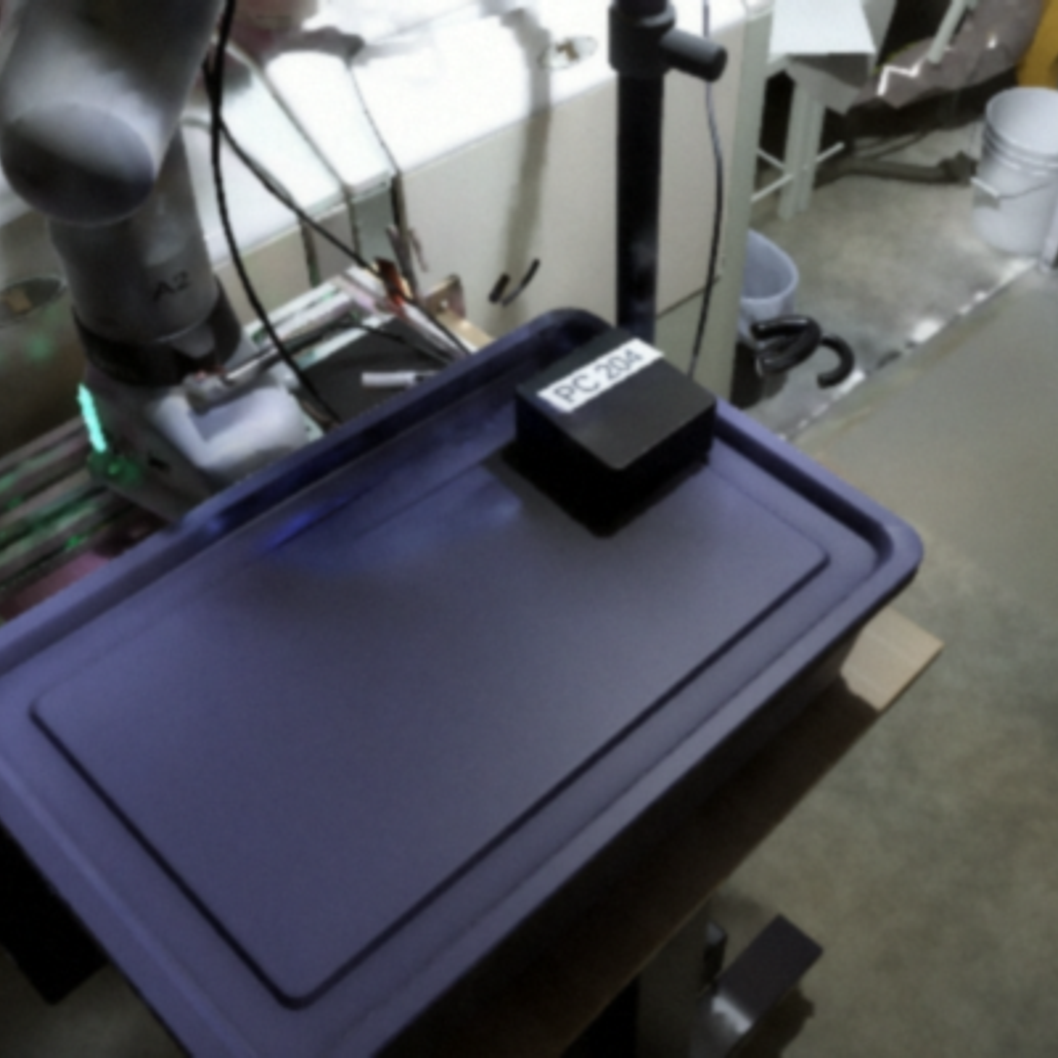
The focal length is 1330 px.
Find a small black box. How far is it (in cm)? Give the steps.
Pixel: (572, 408)
Endpoints: (550, 365), (680, 470)
Size in pixels = sqrt((680 - 550)^2 + (470 - 365)^2) = 167 px
True size: about 13.0 cm
Distance = focal length * true size / size in pixels = 1330 * 13.0 / 167 = 103.5 cm
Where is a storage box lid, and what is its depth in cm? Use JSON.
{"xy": [358, 768], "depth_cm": 84.1}
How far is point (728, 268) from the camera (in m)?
2.049
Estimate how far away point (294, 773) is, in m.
0.835
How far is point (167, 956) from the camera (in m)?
0.757
